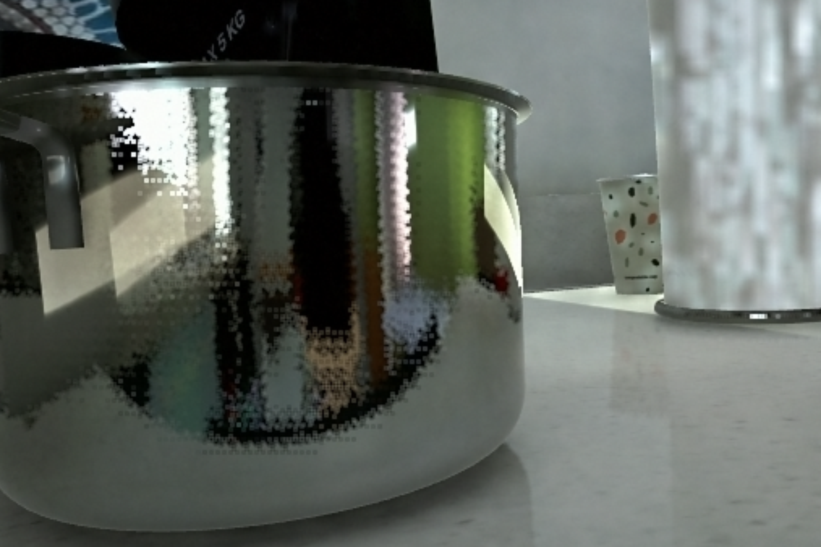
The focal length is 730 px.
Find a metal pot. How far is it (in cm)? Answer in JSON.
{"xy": [130, 214], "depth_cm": 15.3}
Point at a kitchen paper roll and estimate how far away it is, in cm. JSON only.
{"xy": [776, 4], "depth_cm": 45.1}
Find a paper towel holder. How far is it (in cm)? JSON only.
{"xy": [776, 318], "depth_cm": 44.5}
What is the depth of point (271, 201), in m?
0.156
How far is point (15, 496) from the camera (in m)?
0.173
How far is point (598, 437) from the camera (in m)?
0.232
